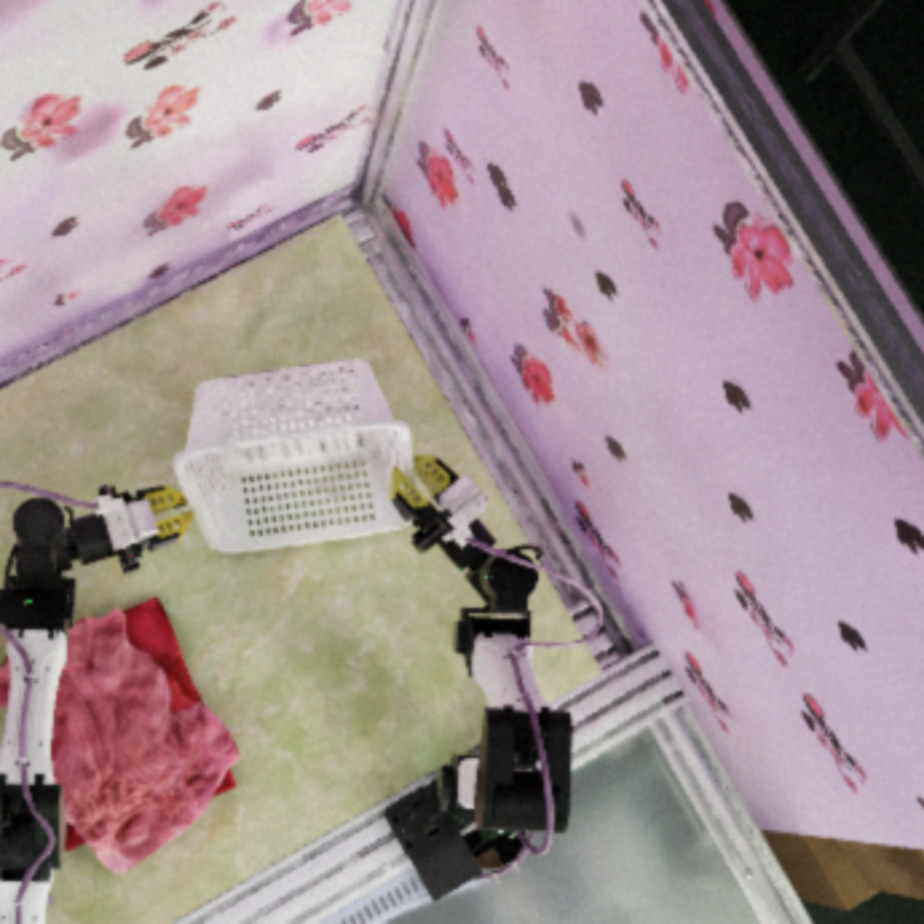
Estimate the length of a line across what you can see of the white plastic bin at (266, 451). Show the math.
Actual span ≈ 26.8 cm
Opposite edges: (174, 473), (412, 439)
Span in the image = √((412 − 174)² + (473 − 439)²) = 240 px
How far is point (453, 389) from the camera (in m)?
2.187
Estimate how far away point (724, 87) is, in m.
1.152
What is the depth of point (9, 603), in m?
1.785
